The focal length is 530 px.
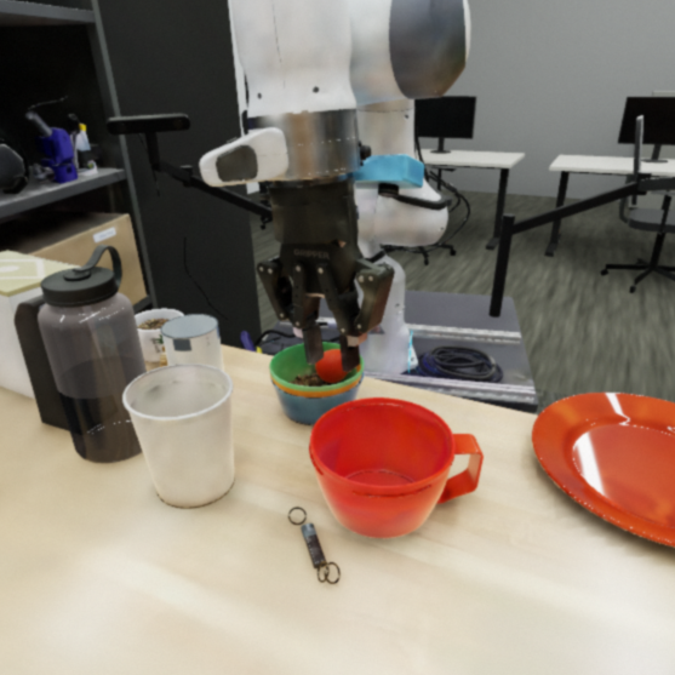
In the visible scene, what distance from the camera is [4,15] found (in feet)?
3.85

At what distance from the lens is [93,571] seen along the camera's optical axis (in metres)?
0.47

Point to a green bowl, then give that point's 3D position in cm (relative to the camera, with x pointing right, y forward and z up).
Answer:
(282, 360), at (-7.2, 70.2, -3.1)

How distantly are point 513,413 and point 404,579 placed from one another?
304mm

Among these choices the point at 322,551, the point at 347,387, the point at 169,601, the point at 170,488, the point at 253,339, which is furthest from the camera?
the point at 253,339

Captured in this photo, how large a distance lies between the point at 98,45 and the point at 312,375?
1.21 meters

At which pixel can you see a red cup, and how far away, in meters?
(356,465), 0.577 meters

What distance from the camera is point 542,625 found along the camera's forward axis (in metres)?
0.41

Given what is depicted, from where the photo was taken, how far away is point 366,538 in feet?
1.63

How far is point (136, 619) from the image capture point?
1.387 feet

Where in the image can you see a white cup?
(184, 440)

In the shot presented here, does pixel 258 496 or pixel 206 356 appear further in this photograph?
pixel 206 356

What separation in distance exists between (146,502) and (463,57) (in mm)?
511

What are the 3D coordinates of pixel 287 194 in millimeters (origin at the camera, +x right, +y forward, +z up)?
(-39, 428, 114)

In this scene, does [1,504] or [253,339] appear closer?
[1,504]

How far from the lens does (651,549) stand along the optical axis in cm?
48.0

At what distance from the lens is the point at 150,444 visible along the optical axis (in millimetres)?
493

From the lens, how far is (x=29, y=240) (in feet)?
4.46

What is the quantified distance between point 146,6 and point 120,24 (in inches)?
3.88

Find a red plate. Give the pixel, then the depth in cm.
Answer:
(602,442), 61.3 cm

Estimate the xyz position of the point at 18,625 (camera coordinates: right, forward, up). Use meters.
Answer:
(-0.252, 0.419, -0.228)
